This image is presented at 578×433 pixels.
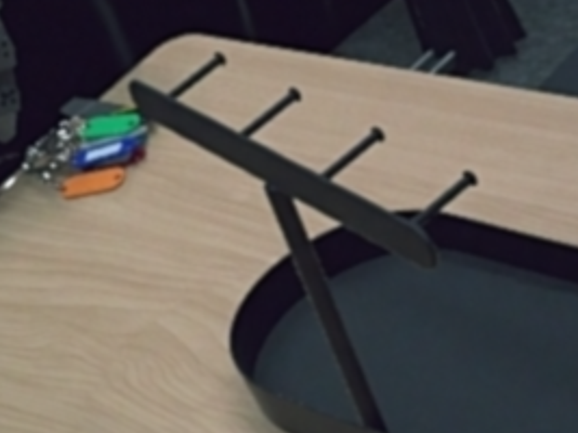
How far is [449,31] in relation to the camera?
257.5 cm

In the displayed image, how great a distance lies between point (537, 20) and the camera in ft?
8.700

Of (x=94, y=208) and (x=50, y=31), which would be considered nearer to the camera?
(x=94, y=208)

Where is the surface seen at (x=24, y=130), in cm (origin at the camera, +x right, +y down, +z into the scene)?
(-30.9, -10.0, 247.0)

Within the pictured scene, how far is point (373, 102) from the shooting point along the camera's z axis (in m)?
1.337

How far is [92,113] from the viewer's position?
1468mm

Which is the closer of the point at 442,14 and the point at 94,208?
the point at 94,208

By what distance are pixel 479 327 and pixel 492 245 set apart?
0.179 ft

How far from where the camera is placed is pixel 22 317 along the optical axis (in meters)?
1.296

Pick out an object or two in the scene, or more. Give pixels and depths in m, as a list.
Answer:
- black peg stand [470, 334]: 1.110 m

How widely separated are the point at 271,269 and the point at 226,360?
0.057 meters

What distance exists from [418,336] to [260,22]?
1.575m

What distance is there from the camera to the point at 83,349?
1242 millimetres

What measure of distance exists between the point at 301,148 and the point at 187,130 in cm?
32.1

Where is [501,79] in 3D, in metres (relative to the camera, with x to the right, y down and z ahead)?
(0.260, -0.169, 2.576)

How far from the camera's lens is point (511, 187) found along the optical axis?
1.205 meters

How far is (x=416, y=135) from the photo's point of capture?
1.287m

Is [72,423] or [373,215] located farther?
[72,423]
